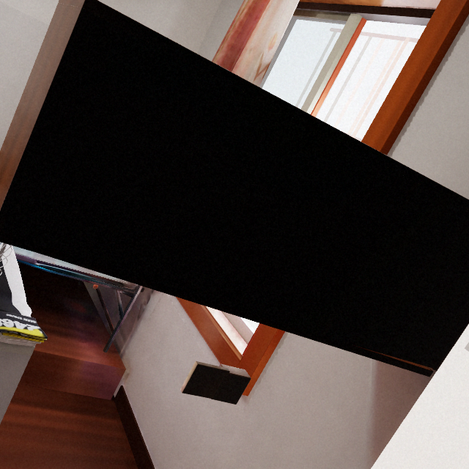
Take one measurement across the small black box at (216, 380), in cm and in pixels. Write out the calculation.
Physical size ≈ 7.8 cm
Edges: (212, 399), (220, 364)
Size in the image = √((220 − 212)² + (399 − 364)²) = 36 px
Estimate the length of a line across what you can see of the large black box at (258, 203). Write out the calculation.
Physical size ≈ 42.9 cm
Edges: (217, 309), (296, 107)
Size in the image = √((296 − 217)² + (309 − 107)²) = 217 px
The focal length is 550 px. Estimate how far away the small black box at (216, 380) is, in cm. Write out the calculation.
Depth = focal length × physical size ÷ size in the image = 550 × 7.8 ÷ 36 = 119.2 cm
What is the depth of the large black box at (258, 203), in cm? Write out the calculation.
Depth = focal length × physical size ÷ size in the image = 550 × 42.9 ÷ 217 = 108.7 cm
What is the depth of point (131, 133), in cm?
91.9
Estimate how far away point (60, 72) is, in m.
0.84
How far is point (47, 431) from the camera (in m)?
2.52
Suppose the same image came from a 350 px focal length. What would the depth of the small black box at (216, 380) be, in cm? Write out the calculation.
Depth = focal length × physical size ÷ size in the image = 350 × 7.8 ÷ 36 = 75.8 cm
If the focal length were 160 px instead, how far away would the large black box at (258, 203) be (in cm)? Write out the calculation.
Depth = focal length × physical size ÷ size in the image = 160 × 42.9 ÷ 217 = 31.6 cm
